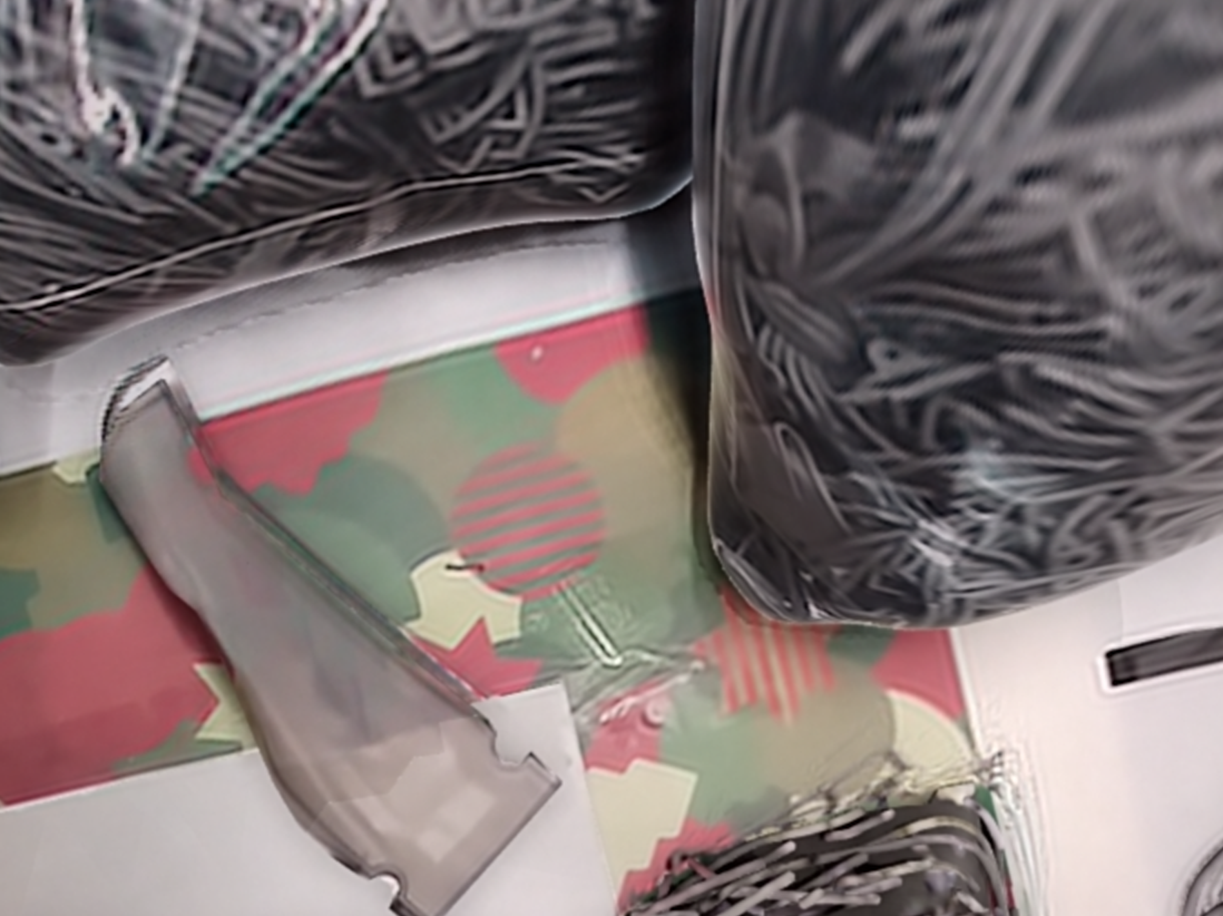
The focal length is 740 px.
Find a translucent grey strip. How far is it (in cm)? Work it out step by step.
Pixel: (356, 755)
Opposite edges: (99, 470), (490, 864)
Span in the image = √((490 − 99)² + (864 − 470)²) = 555 px
Real span ≈ 13.9 cm
Depth = focal length × real span ÷ span in the image = 740 × 13.9 ÷ 555 = 18.5 cm
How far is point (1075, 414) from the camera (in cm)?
9.4
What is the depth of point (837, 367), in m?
0.108
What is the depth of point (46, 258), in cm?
13.4
